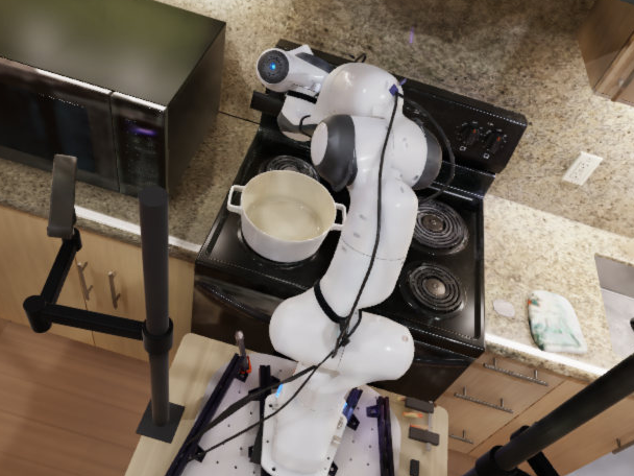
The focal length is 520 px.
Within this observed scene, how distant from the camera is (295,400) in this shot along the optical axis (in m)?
1.039

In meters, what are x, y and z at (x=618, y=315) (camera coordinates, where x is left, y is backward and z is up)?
(-1.025, -1.779, -0.264)

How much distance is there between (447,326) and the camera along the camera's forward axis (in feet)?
4.392

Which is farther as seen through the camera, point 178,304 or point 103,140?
point 178,304

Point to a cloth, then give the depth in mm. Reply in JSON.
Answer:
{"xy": [553, 335], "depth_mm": 1422}

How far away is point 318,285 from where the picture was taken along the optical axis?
2.821 ft

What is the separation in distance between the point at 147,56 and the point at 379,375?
3.190 feet

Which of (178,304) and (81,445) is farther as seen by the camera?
(81,445)

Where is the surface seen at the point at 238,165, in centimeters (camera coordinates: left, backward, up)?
(24.5, -161.8, 22.6)

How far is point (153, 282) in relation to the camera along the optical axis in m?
0.714

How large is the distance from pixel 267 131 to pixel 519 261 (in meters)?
0.886

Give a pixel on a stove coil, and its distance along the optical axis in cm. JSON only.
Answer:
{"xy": [430, 220], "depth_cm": 154.9}

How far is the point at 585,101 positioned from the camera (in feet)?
4.872

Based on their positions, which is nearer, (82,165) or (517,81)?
(82,165)

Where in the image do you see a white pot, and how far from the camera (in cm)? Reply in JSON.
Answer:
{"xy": [284, 229], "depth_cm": 140.2}

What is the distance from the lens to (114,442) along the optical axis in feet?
6.040

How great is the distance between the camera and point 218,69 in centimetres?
156.4

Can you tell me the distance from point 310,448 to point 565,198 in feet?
4.021

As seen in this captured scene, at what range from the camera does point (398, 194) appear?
76.4 centimetres

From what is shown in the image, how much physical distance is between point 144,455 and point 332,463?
39.9 centimetres
